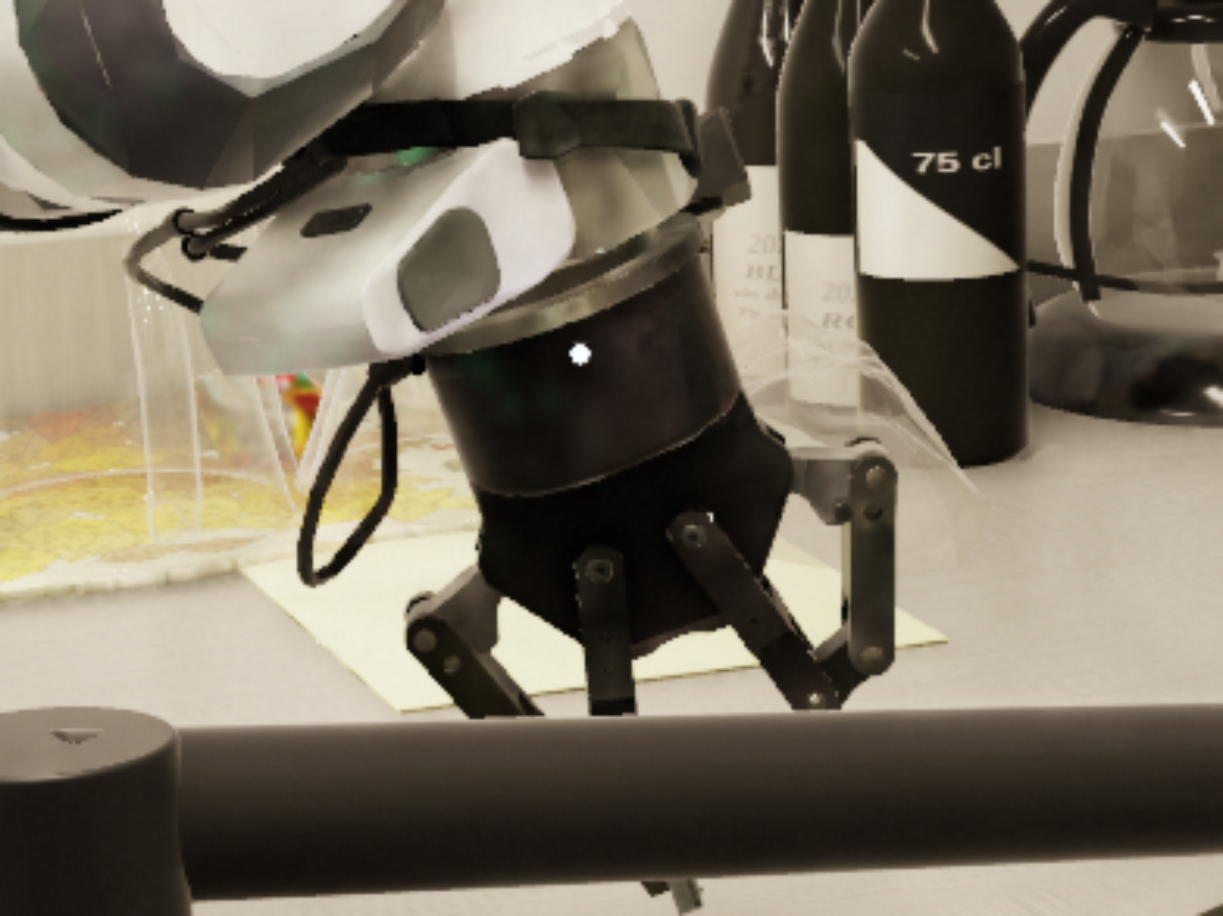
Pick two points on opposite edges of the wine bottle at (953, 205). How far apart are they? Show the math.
Actual size: about 7.4 cm
Endpoints: (851, 207), (1025, 204)
Size in pixels = sqrt((1025 - 851)^2 + (207 - 204)^2) = 174 px
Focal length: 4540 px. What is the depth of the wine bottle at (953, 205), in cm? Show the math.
Depth = focal length * actual size / size in pixels = 4540 * 7.4 / 174 = 193.1 cm
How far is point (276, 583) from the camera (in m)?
1.785
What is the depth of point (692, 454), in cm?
114.5
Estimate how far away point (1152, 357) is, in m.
2.036
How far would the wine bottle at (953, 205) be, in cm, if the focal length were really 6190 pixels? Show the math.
Depth = focal length * actual size / size in pixels = 6190 * 7.4 / 174 = 263.3 cm
